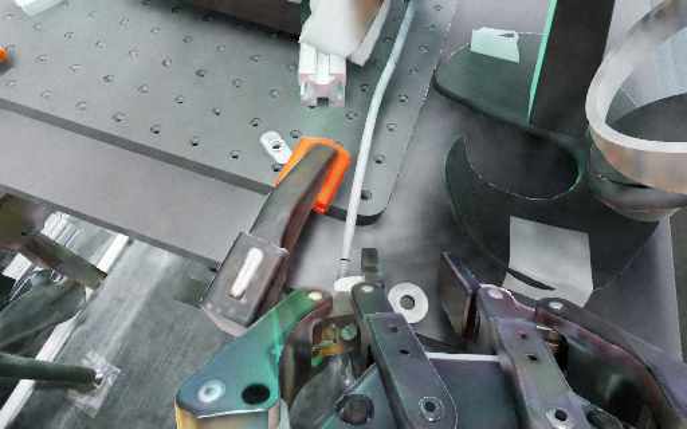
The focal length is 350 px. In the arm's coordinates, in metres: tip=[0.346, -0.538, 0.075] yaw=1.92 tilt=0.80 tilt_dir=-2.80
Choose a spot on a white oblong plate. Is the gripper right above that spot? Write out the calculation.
White oblong plate: pixel (270, 137)
Where the gripper would land: (402, 273)
Offset right in the image ≈ -0.075 m
Offset up in the image ≈ 0.073 m
Image right, in the arm's axes = (cos(yaw), sin(yaw)) = (cos(1.92), sin(1.92)) = (-0.342, 0.940)
Image up, in the arm's axes = (-sin(yaw), cos(yaw)) = (-0.940, -0.342)
Move = offset right × image right + offset up × image up = -0.075 × (-0.342, 0.940) + 0.073 × (-0.940, -0.342) = (-0.043, -0.095) m
New position = tip + move = (0.346, -0.538) + (-0.043, -0.095) = (0.303, -0.633) m
Distance to move = √((-0.043)² + (-0.095)²) = 0.104 m
Lined up (within 0.02 m)? 0.104 ≥ 0.02, so no
